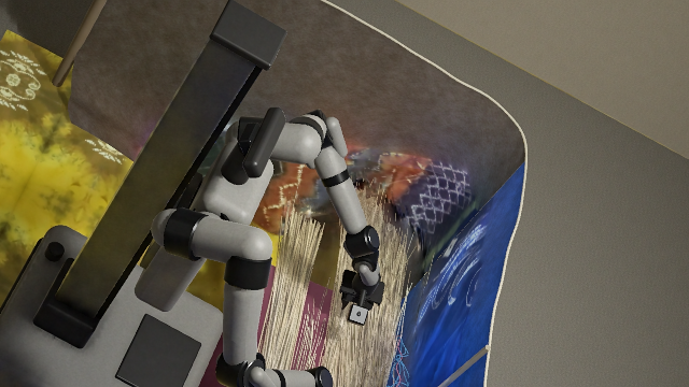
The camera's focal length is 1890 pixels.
<question>Pick the nearer of the surface at (137, 175) and the surface at (281, 323).</question>
<answer>the surface at (137, 175)</answer>
<question>Where along the depth axis is the surface at (184, 334), counting from the camera, in meters?</question>
<answer>about 4.37 m</answer>
<question>How far is the pole at (465, 366) from where the picture was taken, in meters?</question>
<answer>about 4.11 m</answer>
<question>Estimate the distance from the camera to the surface at (139, 287). In meters, please.</question>
<answer>about 4.02 m</answer>
